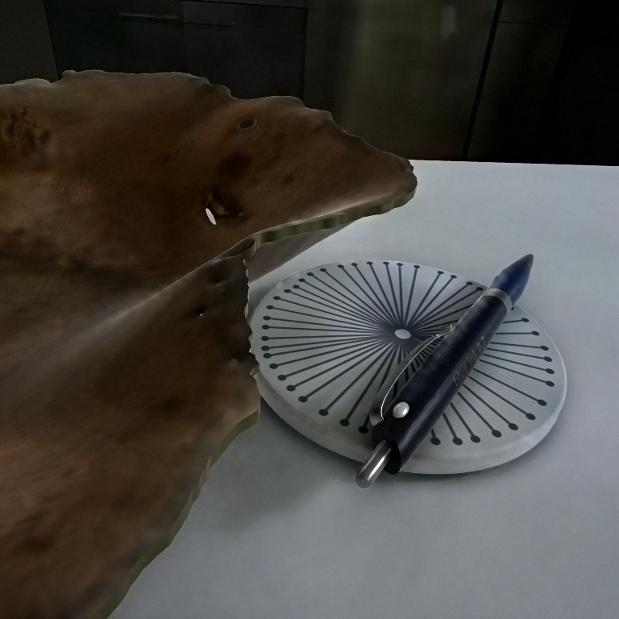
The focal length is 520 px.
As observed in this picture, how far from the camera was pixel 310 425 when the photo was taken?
5.44 inches

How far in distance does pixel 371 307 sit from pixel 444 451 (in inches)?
2.56

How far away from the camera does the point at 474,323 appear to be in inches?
6.32

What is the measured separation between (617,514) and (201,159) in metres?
0.19

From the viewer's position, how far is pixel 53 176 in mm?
218

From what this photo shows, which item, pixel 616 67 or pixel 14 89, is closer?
pixel 14 89

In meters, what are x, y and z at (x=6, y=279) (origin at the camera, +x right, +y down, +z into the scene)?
(-0.108, -0.011, 0.186)

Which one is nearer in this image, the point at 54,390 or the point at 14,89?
the point at 54,390

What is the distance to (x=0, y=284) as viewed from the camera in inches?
7.23

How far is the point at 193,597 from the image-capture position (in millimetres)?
107

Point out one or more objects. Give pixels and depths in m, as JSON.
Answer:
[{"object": "dark blue pen", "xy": [439, 380], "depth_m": 0.137}]

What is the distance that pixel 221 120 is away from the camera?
23.3 centimetres

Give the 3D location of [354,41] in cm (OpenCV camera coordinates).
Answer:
(14.9, -89.3, 174.3)

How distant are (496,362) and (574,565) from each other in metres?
0.06

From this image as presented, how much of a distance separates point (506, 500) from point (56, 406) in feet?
0.35

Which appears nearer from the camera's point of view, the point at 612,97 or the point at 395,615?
the point at 395,615

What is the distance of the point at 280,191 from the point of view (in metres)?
0.20

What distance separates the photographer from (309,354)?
161 mm
